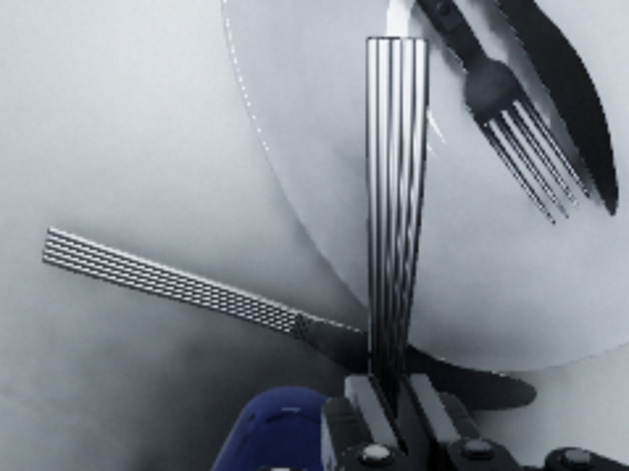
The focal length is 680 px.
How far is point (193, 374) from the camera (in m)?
0.282
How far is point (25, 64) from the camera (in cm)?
25.2
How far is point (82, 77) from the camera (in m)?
0.252
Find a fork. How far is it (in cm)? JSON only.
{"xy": [485, 101], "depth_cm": 23.2}
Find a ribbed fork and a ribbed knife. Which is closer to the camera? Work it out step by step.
Ribbed fork: pixel (401, 114), depth ≈ 14.4 cm
Ribbed knife: pixel (356, 351), depth ≈ 26.8 cm
Compare the depths: 14.4 < 26.8
Closer: ribbed fork
